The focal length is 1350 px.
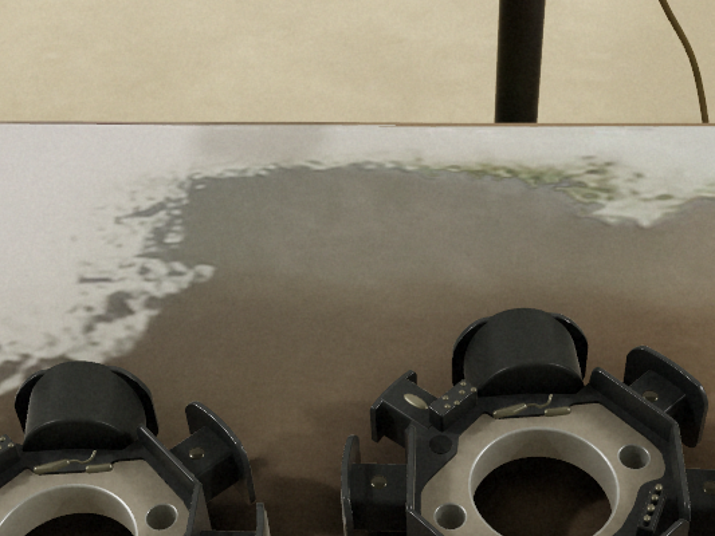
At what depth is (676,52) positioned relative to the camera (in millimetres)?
1891

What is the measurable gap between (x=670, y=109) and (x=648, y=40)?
6.53 inches

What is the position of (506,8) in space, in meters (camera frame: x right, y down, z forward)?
(0.127, -0.221, 1.155)

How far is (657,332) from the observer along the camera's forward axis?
0.341 m

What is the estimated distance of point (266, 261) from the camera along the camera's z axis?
14.47 inches

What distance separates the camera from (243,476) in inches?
11.44

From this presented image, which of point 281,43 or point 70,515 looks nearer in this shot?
point 70,515

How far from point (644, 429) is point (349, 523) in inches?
2.62

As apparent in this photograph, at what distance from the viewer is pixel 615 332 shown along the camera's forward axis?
0.342 metres

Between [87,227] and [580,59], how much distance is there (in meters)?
1.581

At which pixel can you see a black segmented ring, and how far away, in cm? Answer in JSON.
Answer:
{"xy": [519, 374], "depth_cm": 29.4}

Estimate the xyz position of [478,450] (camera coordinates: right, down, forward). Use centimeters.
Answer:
(2.6, 3.9, 28.9)

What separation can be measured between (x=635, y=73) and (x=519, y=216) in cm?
154.1

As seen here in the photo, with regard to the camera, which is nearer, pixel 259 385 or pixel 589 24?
pixel 259 385

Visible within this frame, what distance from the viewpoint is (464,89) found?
1850 millimetres

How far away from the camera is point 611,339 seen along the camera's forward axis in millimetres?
340

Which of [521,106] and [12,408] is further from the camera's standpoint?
[521,106]

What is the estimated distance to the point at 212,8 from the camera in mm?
2037
